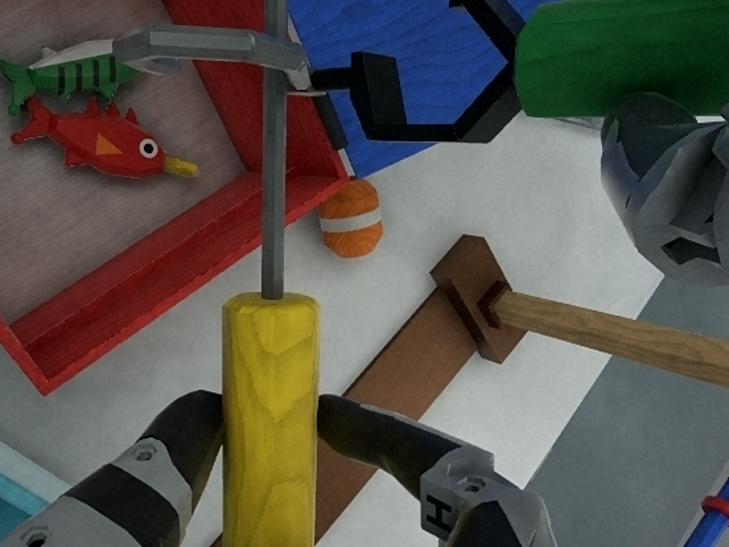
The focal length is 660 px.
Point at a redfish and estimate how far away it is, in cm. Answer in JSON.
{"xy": [97, 145], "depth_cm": 27.4}
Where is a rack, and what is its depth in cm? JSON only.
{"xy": [431, 358], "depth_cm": 42.4}
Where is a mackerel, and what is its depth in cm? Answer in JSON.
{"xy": [58, 69], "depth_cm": 26.0}
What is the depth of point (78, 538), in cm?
9.9
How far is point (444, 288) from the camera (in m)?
0.41
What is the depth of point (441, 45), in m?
0.24
